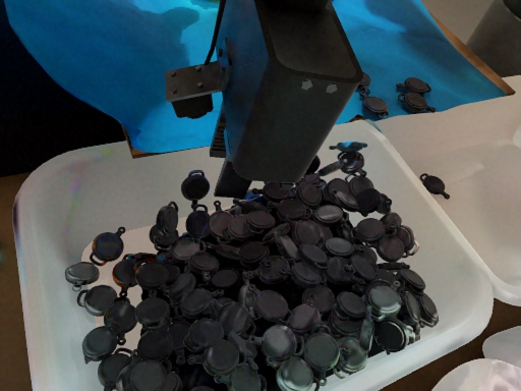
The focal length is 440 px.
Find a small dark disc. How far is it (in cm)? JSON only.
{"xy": [143, 256], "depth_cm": 36.5}
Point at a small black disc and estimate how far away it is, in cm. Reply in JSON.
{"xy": [100, 341], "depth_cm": 32.4}
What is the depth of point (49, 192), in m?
0.342
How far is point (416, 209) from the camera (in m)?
0.401
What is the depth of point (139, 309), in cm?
33.7
